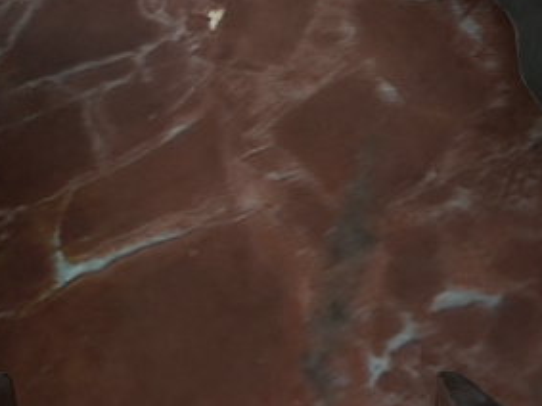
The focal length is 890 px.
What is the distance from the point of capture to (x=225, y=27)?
228 millimetres

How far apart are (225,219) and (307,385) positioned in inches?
1.73

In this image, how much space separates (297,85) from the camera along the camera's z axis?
0.709 feet

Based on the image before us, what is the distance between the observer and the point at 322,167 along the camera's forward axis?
20.5 cm

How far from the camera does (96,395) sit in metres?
0.196

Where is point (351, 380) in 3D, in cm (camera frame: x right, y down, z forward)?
(1.7, 3.7, 18.4)

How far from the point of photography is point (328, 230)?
19.8cm

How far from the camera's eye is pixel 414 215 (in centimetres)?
19.5

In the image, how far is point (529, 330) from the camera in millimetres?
179

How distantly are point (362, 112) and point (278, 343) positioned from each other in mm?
58

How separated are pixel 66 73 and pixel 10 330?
0.226ft

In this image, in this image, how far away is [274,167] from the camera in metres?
0.208

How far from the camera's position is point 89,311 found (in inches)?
8.06

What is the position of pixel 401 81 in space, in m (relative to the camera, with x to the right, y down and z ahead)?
(0.031, -0.029, 0.210)

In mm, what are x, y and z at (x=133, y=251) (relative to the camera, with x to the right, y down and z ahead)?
(-32, 11, 208)
